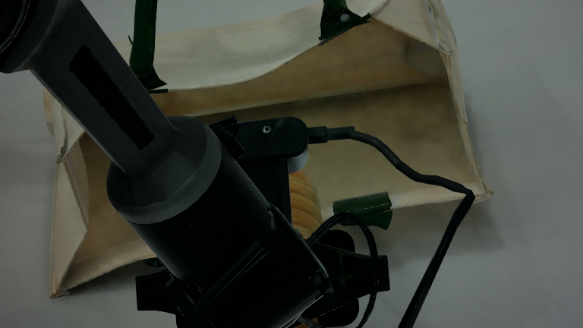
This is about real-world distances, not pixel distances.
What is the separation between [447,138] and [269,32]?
163 mm

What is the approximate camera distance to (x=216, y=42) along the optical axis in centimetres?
137.2

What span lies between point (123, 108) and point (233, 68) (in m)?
0.54

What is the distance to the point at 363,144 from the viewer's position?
1.33m

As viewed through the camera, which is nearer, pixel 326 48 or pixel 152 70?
pixel 152 70

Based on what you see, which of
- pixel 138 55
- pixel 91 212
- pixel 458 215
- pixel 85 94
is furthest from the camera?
pixel 91 212

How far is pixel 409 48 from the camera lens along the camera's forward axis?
1357 mm

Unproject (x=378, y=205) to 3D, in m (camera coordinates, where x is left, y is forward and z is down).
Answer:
(-0.059, 1.217, 0.028)

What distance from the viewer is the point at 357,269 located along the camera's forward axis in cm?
102.3

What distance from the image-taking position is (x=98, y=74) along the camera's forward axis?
0.76 meters

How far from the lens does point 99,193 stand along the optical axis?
4.364ft

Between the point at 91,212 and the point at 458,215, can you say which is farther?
the point at 91,212

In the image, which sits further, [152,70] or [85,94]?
[152,70]

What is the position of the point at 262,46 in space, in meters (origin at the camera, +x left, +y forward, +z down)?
(0.022, 1.360, -0.089)

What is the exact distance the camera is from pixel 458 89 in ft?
4.10

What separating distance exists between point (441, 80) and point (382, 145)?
1.421 ft

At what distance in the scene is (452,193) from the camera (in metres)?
1.23

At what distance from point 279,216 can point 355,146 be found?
47.4 centimetres

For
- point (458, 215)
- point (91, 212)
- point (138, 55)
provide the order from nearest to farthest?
point (458, 215)
point (138, 55)
point (91, 212)

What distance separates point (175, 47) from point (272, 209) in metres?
0.52

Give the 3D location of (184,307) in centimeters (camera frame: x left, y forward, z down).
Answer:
(5.1, 85.5, 6.8)

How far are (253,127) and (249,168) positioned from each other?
2.4cm

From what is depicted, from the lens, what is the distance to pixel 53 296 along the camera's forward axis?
1240mm
